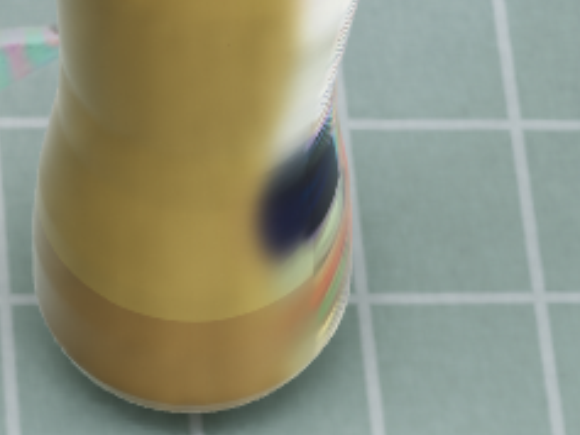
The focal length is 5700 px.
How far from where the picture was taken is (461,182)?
1256 millimetres

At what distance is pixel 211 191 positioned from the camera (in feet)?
3.761

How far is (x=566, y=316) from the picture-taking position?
1237mm

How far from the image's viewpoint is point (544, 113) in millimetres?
1270

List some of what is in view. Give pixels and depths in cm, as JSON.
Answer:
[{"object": "orange drink bottle", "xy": [155, 1], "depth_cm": 109.9}]

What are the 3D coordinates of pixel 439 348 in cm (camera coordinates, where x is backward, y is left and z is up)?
(-122.8, -3.2, -2.8)

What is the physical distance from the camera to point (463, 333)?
123.1 cm

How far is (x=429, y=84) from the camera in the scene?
4.170 feet

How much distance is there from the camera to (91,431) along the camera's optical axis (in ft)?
3.950

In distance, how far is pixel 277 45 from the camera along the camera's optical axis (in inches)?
43.73
